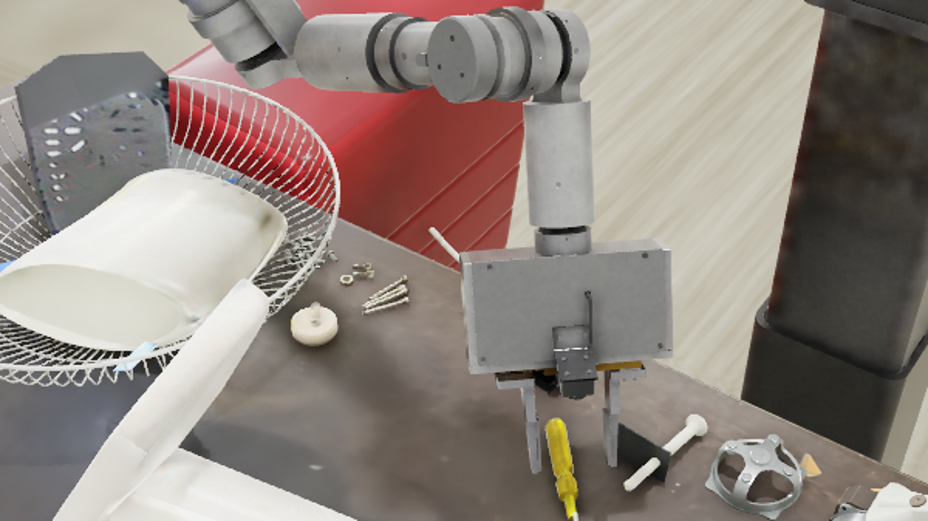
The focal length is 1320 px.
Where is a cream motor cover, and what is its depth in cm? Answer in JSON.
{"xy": [105, 280], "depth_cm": 119.1}
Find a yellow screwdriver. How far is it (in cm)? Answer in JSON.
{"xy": [560, 444], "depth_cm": 107.6}
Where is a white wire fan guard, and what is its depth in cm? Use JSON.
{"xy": [133, 359], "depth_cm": 103.1}
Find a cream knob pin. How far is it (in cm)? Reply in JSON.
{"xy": [638, 447], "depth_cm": 106.7}
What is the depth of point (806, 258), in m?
1.229
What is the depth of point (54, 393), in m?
1.129
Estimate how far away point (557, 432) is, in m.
1.086
